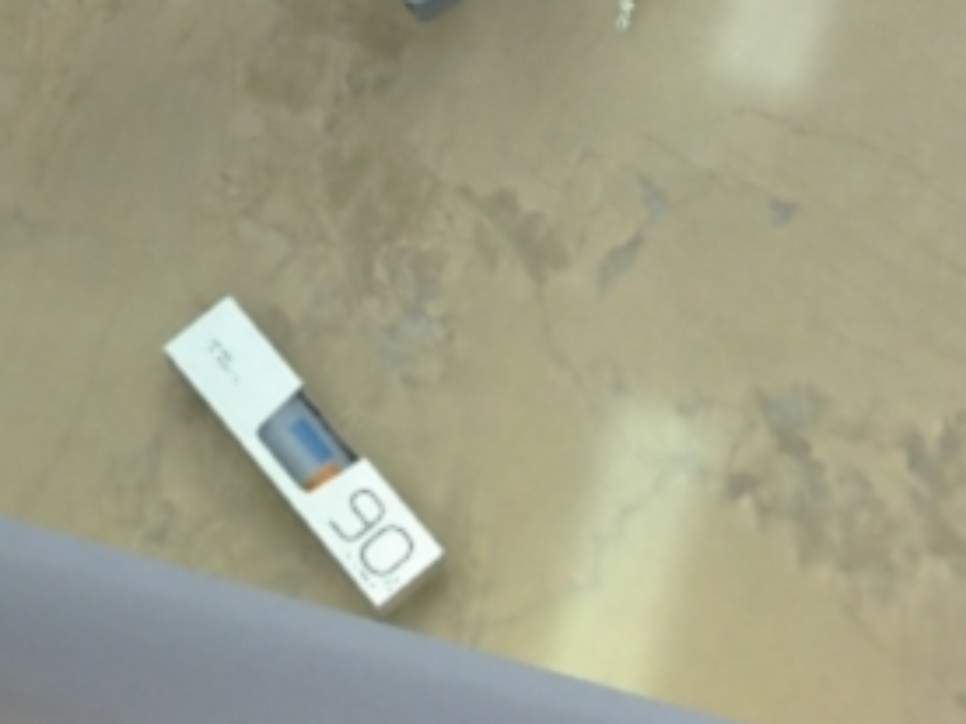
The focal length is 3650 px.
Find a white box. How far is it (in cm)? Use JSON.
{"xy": [379, 526], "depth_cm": 192.2}
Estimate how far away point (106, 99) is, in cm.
204.5
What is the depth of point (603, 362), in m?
1.986
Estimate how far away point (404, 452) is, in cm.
197.8
